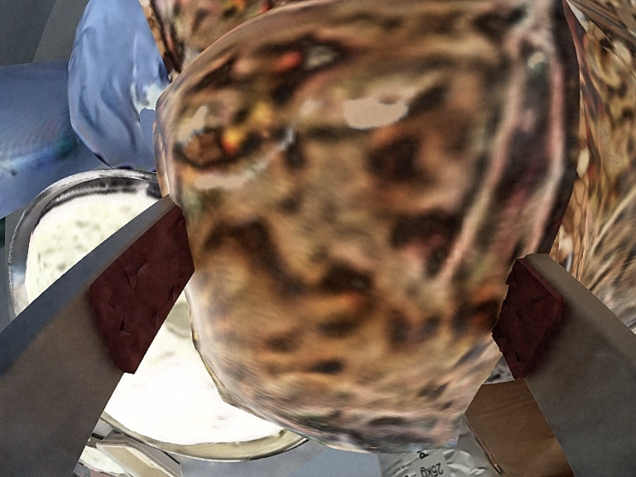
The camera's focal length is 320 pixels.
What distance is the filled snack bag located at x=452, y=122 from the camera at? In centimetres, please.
about 4.3 centimeters

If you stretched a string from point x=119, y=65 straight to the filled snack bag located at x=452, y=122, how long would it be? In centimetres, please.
about 26.6 centimeters

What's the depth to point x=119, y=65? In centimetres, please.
about 19.9 centimeters

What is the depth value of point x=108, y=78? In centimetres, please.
about 19.7 centimeters

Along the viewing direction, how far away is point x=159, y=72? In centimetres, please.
about 20.8 centimeters

